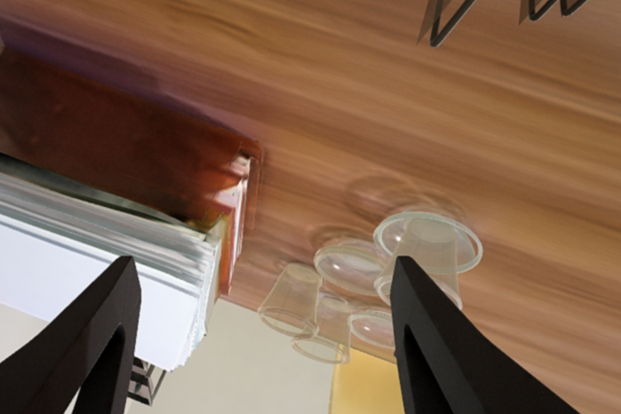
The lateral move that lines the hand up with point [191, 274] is 8.4 cm left.
